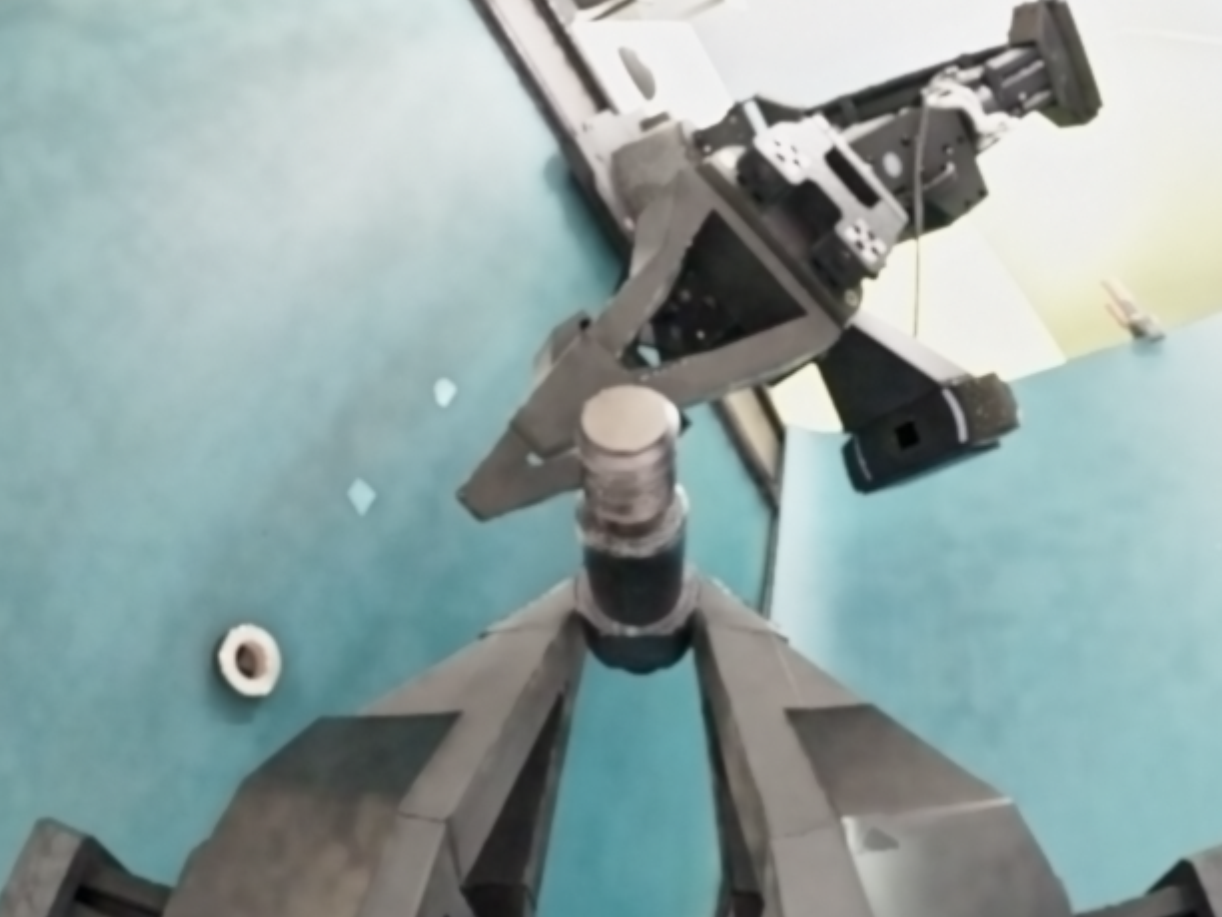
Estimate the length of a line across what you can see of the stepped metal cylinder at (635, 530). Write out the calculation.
True size: about 1.4 cm
Opposite edges: (577, 530), (686, 530)
Size in pixels = 686 - 577 = 109 px
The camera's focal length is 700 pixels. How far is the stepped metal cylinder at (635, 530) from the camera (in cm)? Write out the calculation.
Depth = focal length * true size / size in pixels = 700 * 1.4 / 109 = 9.0 cm
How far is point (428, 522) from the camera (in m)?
0.335
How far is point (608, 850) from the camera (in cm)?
38.2
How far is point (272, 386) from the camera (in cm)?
26.7
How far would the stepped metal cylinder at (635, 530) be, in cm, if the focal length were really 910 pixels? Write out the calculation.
Depth = focal length * true size / size in pixels = 910 * 1.4 / 109 = 11.7 cm
